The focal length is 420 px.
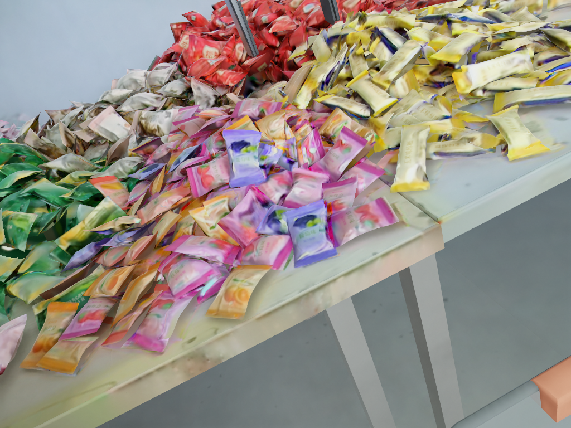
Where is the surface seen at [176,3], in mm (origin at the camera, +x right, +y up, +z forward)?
(-226, 436, 864)

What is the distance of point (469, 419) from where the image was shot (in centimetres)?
51.6

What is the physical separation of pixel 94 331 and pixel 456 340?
0.95 metres

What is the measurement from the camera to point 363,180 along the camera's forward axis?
1.242 ft

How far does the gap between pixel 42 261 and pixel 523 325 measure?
104.7 centimetres

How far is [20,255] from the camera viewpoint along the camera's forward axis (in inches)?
17.54

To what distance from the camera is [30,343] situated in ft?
1.20

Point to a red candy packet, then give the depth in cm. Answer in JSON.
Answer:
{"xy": [266, 59], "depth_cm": 64.5}

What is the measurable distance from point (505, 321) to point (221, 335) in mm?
976

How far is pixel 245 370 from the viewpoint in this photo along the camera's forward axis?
1.19 metres

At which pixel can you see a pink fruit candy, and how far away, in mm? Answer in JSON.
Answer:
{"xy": [350, 144], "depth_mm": 402}

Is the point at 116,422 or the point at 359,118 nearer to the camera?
the point at 359,118

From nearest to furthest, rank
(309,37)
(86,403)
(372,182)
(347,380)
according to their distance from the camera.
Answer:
(86,403) < (372,182) < (309,37) < (347,380)

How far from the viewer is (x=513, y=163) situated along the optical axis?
348 millimetres

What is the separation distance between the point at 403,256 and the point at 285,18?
49.7cm

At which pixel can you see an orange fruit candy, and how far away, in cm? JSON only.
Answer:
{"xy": [231, 291], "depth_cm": 31.4}

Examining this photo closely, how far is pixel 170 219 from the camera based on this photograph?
39.3 centimetres

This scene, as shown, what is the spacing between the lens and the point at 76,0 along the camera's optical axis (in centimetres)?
80.7

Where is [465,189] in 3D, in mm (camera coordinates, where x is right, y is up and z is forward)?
(147, 20, 341)
